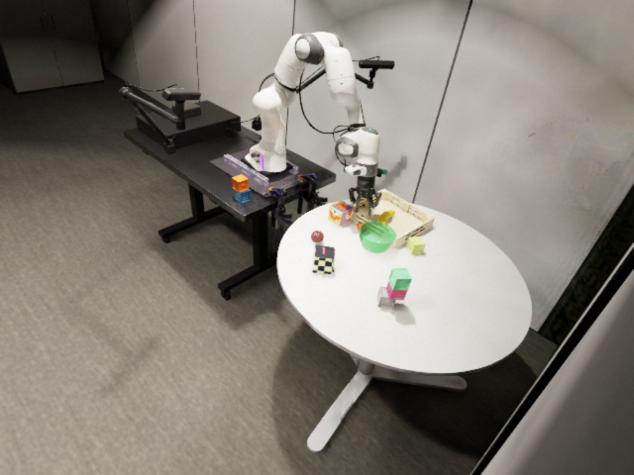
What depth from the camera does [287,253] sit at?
1639mm

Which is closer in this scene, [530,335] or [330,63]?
[330,63]

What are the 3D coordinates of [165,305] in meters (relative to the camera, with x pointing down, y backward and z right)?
(0.379, -2.313, -0.843)

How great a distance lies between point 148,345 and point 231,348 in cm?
41.5

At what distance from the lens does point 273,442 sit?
1778 millimetres

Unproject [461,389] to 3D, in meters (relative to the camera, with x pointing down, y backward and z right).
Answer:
(0.757, -2.062, 0.717)

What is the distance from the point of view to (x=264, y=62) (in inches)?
125.53

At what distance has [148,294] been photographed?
236.2cm

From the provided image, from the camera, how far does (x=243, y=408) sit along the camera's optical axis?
6.187 ft

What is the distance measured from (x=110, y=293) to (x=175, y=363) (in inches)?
25.25

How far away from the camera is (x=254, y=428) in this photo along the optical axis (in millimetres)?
1816

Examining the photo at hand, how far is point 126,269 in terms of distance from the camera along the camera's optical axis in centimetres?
249.8

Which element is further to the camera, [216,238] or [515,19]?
[216,238]

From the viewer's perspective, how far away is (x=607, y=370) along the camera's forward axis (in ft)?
1.096

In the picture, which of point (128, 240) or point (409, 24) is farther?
point (128, 240)

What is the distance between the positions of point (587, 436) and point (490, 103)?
2174 millimetres

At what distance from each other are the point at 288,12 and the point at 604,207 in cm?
226.6
